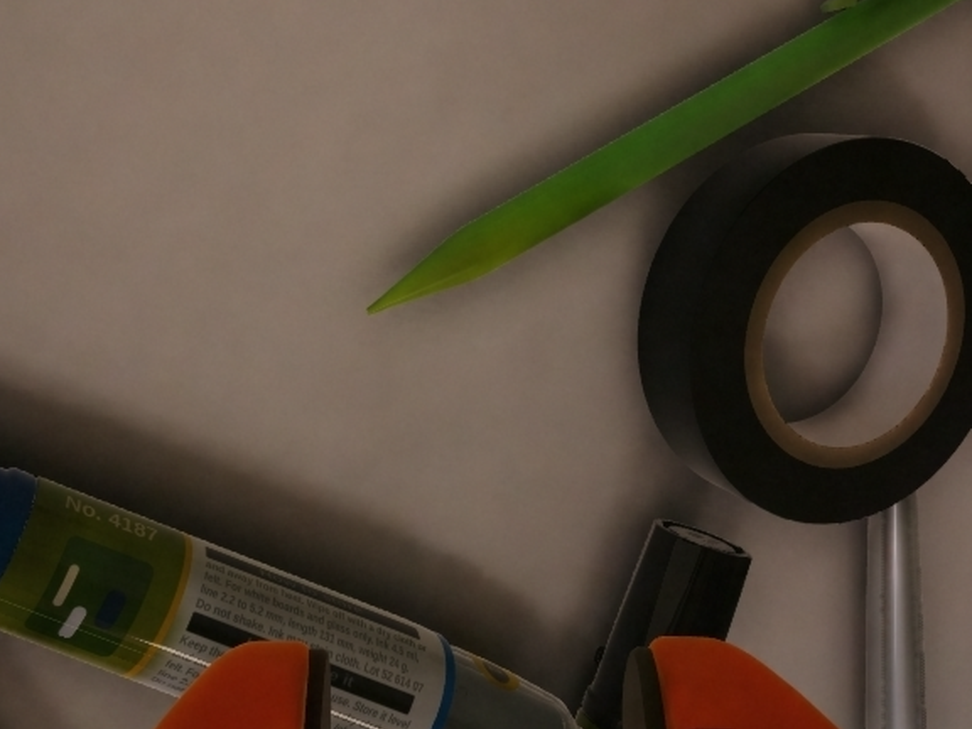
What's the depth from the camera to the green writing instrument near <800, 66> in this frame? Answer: 18.6 cm.
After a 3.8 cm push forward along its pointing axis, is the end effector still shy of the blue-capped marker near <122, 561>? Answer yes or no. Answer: Yes.
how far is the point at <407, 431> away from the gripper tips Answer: 11.3 cm.
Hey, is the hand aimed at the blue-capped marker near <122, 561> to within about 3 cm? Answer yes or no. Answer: No.
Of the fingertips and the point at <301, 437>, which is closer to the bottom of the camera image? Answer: The fingertips.
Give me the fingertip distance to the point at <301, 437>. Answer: 11.0 cm.
